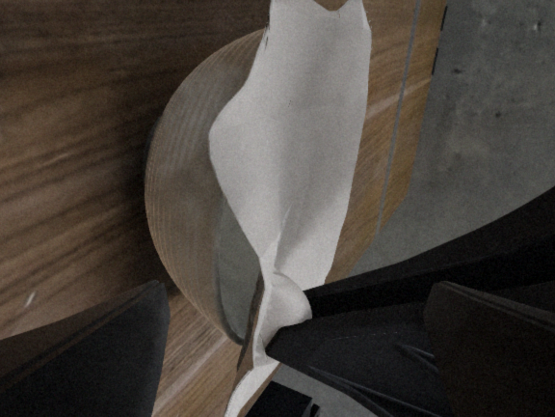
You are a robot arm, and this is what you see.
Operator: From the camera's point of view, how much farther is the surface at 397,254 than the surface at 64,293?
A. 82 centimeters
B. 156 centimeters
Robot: A. 82 centimeters
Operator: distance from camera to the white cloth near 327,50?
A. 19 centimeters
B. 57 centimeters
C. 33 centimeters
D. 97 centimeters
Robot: A. 19 centimeters
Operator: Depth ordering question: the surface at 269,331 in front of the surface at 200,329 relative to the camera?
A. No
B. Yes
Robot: B. Yes
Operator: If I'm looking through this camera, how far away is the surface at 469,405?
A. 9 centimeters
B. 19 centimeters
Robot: A. 9 centimeters
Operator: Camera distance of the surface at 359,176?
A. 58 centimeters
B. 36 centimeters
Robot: A. 58 centimeters
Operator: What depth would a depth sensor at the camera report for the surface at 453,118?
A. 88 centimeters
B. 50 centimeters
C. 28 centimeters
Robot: A. 88 centimeters
